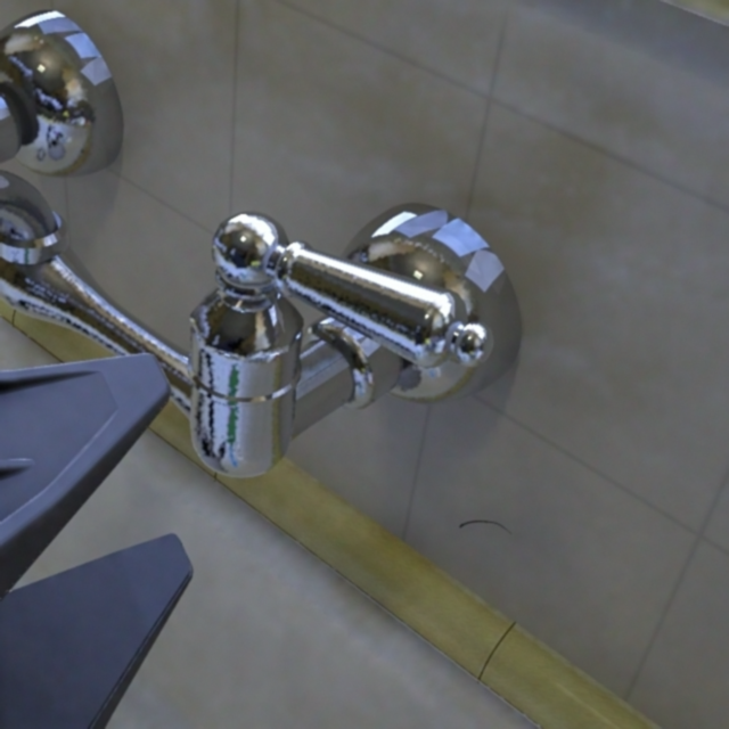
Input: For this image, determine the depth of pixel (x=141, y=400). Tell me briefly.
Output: Estimated at 20.4 centimetres.
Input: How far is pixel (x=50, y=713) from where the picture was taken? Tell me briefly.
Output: Estimated at 21.8 centimetres.
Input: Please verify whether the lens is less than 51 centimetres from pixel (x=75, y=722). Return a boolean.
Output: True
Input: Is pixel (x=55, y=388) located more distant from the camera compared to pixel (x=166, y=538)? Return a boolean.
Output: False
